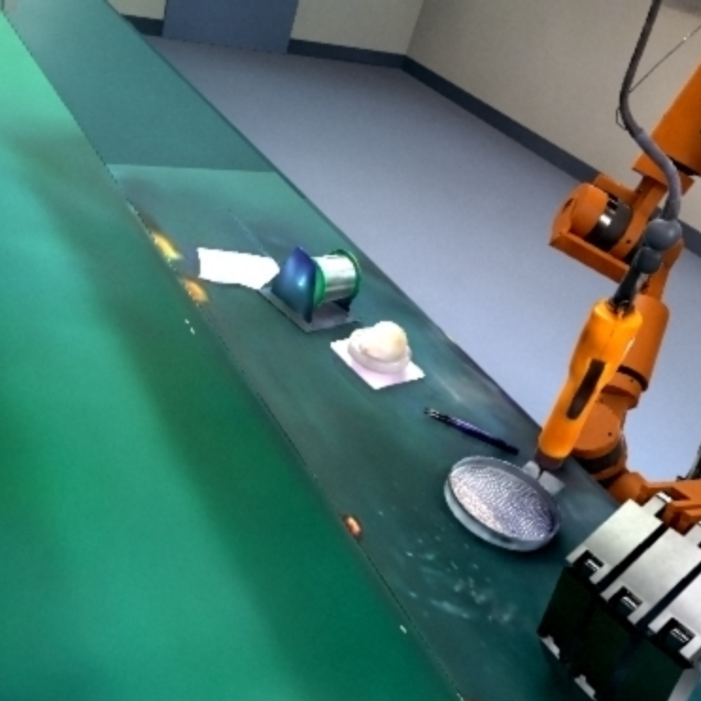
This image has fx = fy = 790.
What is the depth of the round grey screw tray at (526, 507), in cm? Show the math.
True span: about 11.3 cm
Edges: (450, 472), (553, 534)
Span in pixels = sqrt((553 - 450)^2 + (534 - 472)^2) = 120 px
Depth = focal length * true span / span in pixels = 790 * 11.3 / 120 = 74.4 cm
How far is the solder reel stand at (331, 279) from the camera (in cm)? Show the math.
True span: about 11.7 cm
Edges: (292, 322), (353, 256)
Span in pixels = sqrt((353 - 292)^2 + (322 - 256)^2) = 90 px
Depth = focal length * true span / span in pixels = 790 * 11.7 / 90 = 102.7 cm
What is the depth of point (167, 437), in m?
0.757
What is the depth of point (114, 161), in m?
1.266
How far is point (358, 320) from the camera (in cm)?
102.3
